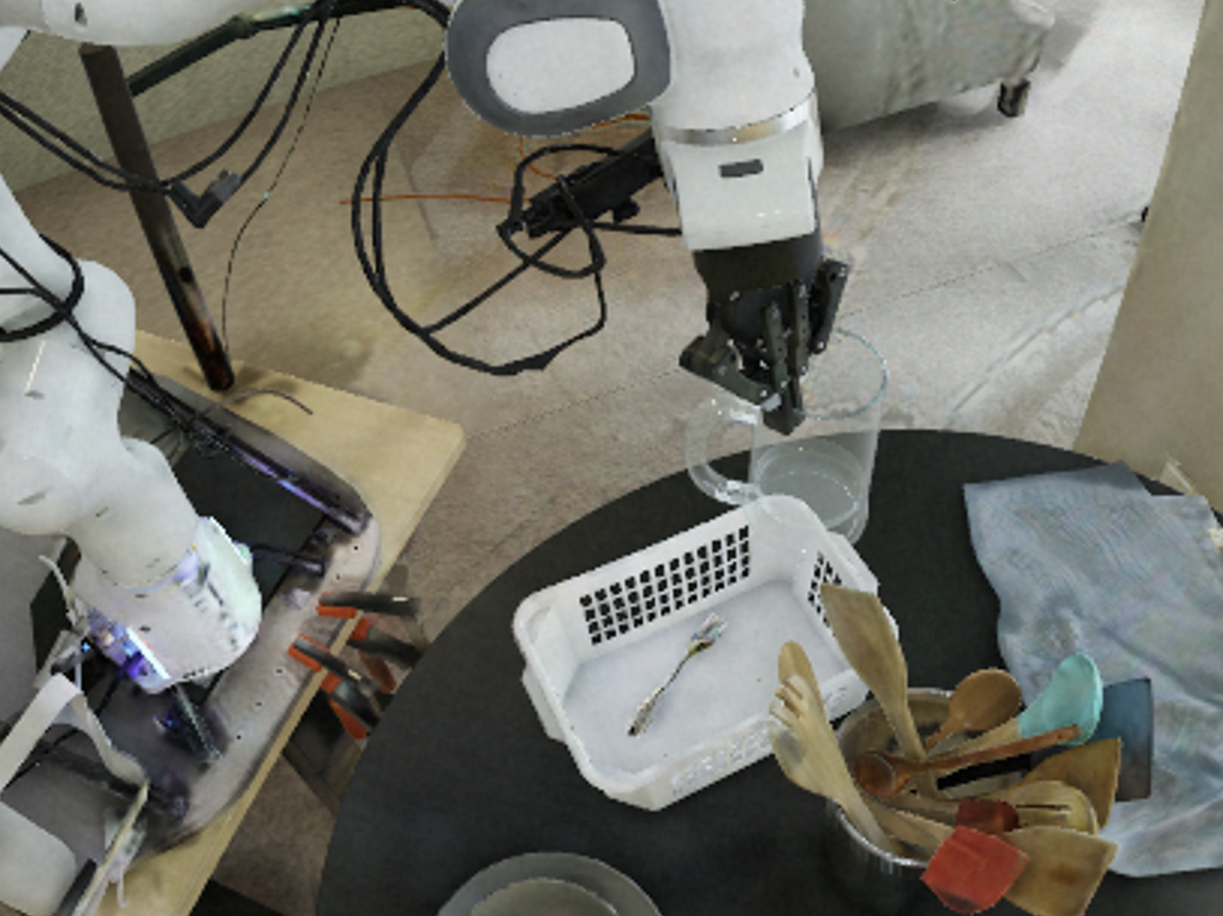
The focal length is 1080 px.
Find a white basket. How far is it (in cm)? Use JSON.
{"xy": [719, 713], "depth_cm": 93.0}
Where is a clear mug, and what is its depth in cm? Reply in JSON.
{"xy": [812, 464], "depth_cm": 70.5}
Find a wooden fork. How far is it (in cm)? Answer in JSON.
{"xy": [821, 770], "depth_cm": 67.1}
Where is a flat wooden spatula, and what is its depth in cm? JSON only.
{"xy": [1053, 896], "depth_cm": 57.1}
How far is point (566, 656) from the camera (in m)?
0.933
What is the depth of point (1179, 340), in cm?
153.5
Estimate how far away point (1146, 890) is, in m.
0.798
